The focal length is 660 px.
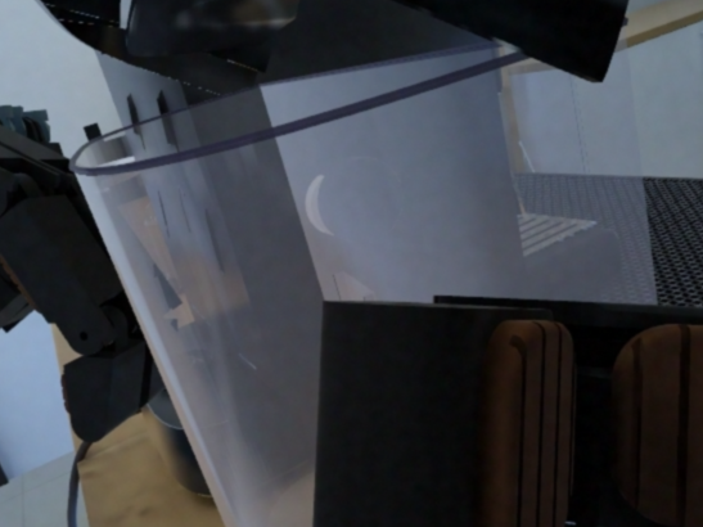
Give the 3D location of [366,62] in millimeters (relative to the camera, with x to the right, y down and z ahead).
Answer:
(8, -107, 355)

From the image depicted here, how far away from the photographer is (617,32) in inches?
2.83

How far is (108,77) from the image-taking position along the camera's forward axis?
1.502 ft

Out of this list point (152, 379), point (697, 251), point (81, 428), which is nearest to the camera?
point (81, 428)

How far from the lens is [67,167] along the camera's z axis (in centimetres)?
22.0

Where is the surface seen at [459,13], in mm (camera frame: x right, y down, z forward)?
(10, -24, 65)

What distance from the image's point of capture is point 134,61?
23.2cm

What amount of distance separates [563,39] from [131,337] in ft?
0.563

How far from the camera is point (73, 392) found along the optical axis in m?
0.182

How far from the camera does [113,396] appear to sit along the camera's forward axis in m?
0.183

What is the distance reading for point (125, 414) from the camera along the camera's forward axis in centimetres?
19.3

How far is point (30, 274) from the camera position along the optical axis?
17.8 centimetres

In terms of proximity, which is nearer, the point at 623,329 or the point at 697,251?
the point at 623,329

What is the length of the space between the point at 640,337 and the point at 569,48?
0.100 feet

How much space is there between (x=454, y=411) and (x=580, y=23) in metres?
0.047

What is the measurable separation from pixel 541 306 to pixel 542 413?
0.019 m

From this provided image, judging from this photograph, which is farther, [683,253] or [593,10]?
[683,253]

